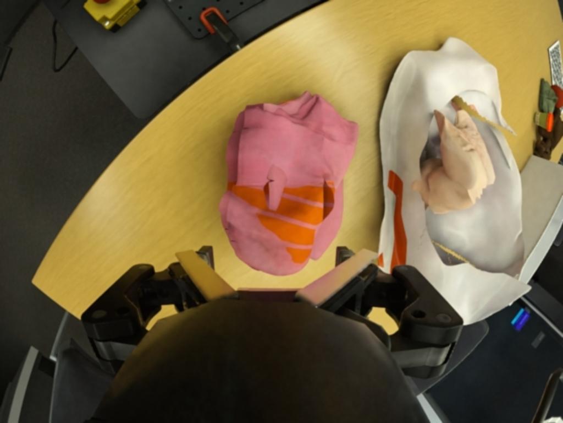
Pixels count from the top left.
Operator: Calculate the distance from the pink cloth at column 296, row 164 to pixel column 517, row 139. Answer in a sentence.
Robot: A string stretched from the pink cloth at column 296, row 164 to pixel column 517, row 139 would measure 64.5 cm.
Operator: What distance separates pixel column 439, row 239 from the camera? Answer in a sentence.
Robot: The distance from the camera to pixel column 439, row 239 is 33.1 cm.
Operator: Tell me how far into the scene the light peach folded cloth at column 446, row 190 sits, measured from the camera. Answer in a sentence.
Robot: Looking through the camera, the light peach folded cloth at column 446, row 190 is about 22.6 cm away.
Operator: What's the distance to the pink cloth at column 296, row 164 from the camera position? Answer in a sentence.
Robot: Along the camera's viewing axis, the pink cloth at column 296, row 164 is 21.1 cm out.
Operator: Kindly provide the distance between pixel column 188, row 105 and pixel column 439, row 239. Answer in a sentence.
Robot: Pixel column 188, row 105 and pixel column 439, row 239 sit about 38.7 cm from each other.
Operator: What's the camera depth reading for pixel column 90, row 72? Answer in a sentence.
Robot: The camera sees pixel column 90, row 72 at a depth of 82.6 cm.
